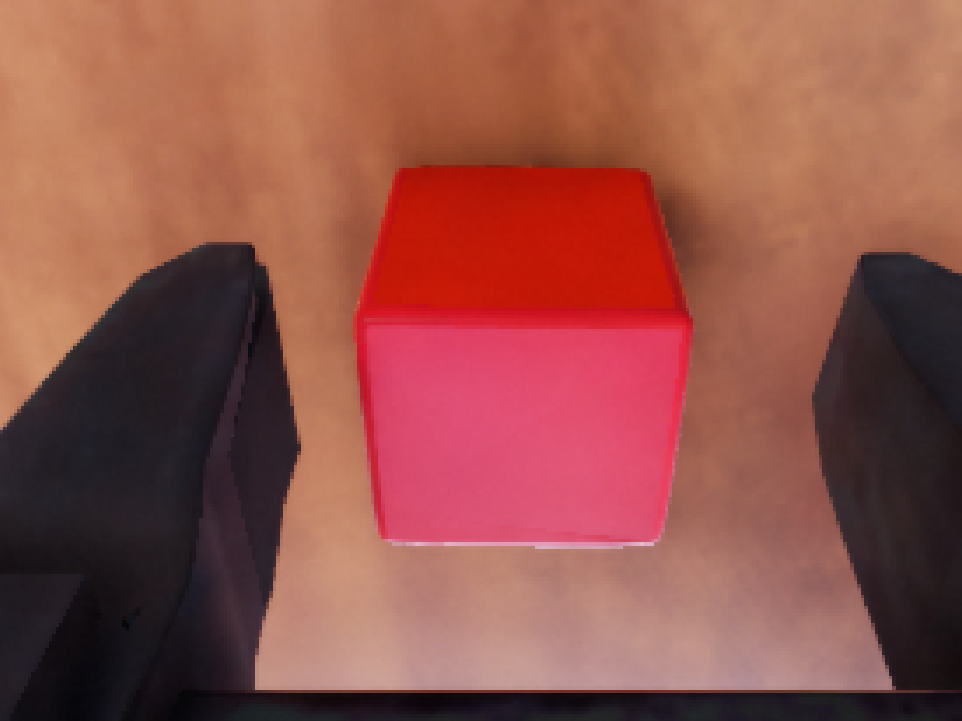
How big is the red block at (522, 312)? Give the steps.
Actual size ≈ 4.0 cm
Edges: (522, 165), (522, 545)
Apparent size = 545 - 165 = 380 px
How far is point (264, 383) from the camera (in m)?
0.071
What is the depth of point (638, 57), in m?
0.089
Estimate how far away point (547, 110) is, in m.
0.093
